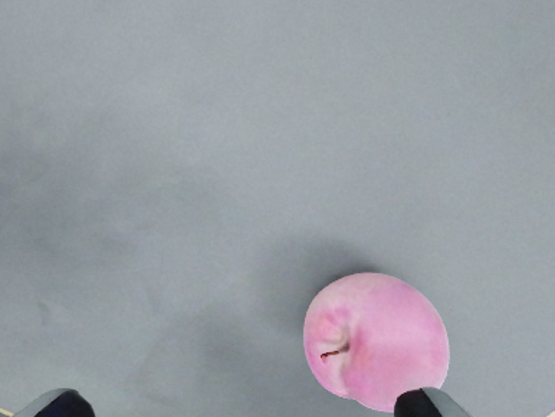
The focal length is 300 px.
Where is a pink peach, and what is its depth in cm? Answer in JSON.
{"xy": [365, 348], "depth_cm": 14.7}
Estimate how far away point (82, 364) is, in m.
0.233
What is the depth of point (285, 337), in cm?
22.5
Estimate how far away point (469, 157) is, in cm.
18.4
